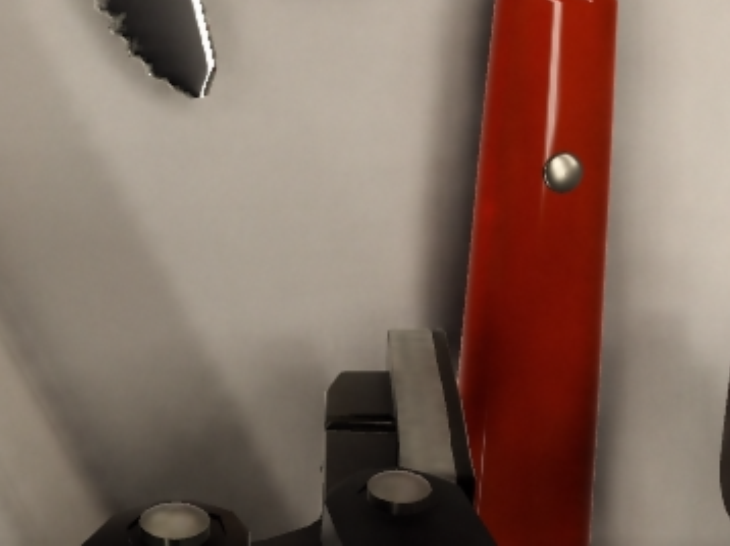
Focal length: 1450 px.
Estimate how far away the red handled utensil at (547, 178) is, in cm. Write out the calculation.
Real size ≈ 1.6 cm
Endpoints: (477, 175), (609, 182)
Size in the image = sqrt((609 - 477)^2 + (182 - 175)^2) = 132 px
Distance = focal length * real size / size in the image = 1450 * 1.6 / 132 = 17.6 cm
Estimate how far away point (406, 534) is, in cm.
11.3
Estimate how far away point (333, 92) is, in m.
0.17
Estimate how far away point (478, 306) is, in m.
0.17
